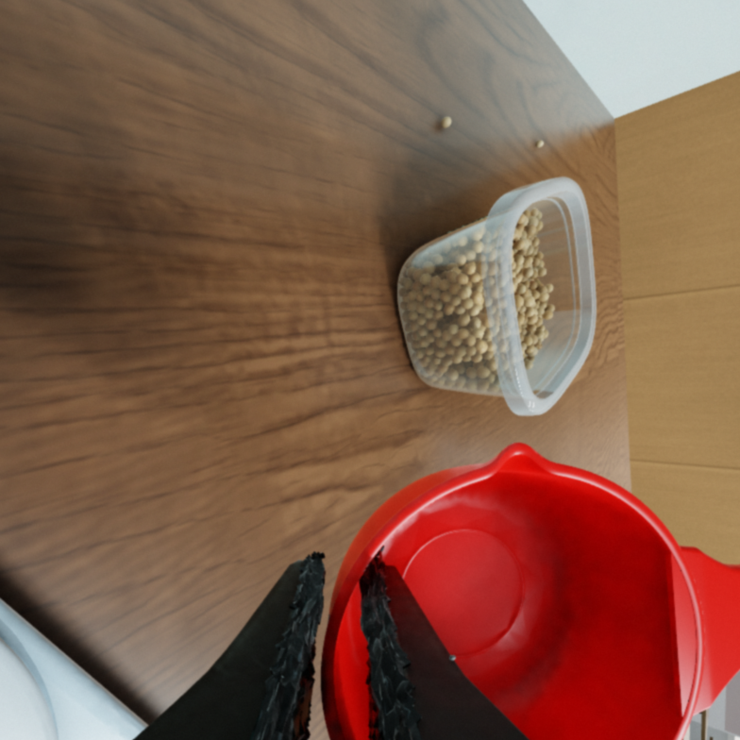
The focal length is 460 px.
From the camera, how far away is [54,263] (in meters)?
0.14

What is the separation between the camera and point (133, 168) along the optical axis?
0.16 meters

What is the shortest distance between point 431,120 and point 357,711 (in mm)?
326

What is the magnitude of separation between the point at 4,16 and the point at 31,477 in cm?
12.7

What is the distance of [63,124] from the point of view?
0.471 ft

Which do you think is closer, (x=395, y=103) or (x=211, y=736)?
(x=211, y=736)

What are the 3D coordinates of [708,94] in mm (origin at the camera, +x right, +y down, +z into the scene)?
(446, -354, 673)

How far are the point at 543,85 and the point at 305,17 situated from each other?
34.5 centimetres

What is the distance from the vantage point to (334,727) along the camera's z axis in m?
0.06

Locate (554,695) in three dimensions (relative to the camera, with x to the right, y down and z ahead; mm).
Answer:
(40, 71, 93)

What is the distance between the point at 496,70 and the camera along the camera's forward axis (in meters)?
0.40

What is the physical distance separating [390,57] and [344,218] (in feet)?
0.35

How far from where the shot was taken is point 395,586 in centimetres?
7.1

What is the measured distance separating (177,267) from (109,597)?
0.12 meters

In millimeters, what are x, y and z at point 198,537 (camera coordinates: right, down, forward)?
(-66, 65, 166)

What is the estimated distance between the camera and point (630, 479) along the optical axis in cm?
85.6

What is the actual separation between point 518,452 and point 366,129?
235 millimetres

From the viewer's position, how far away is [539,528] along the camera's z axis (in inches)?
3.98

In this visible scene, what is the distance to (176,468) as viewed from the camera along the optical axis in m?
0.16
